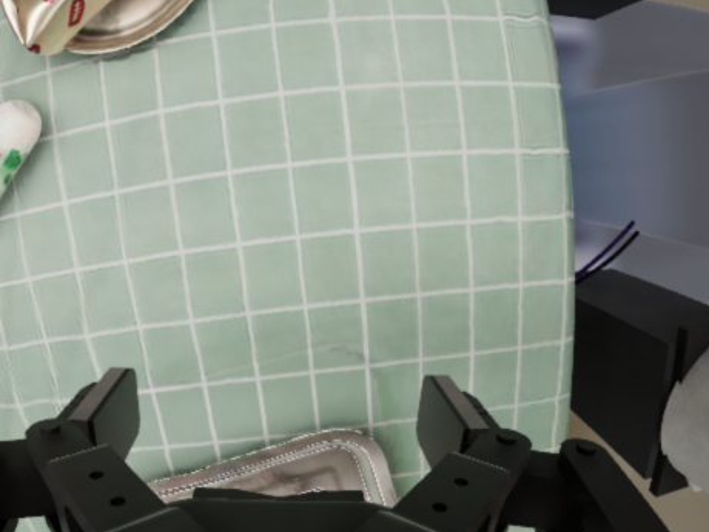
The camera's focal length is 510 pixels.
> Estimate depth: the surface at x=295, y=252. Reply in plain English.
330 millimetres.
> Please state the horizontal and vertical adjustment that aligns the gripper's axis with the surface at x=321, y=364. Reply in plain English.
To center the surface at x=321, y=364 on the tool axis, the gripper moves 27 millimetres to the right and 63 millimetres down.
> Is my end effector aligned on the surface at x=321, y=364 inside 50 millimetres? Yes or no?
No.
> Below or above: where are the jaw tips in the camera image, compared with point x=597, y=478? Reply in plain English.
The jaw tips appear above point x=597, y=478 in the camera image.
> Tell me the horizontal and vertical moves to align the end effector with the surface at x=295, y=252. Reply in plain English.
The offset is 9 millimetres to the right and 16 millimetres up.
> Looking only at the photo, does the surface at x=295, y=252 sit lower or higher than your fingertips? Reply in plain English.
In the photo, the surface at x=295, y=252 appears higher than the fingertips.
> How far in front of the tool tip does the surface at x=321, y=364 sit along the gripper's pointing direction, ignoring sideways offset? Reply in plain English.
188 millimetres forward.
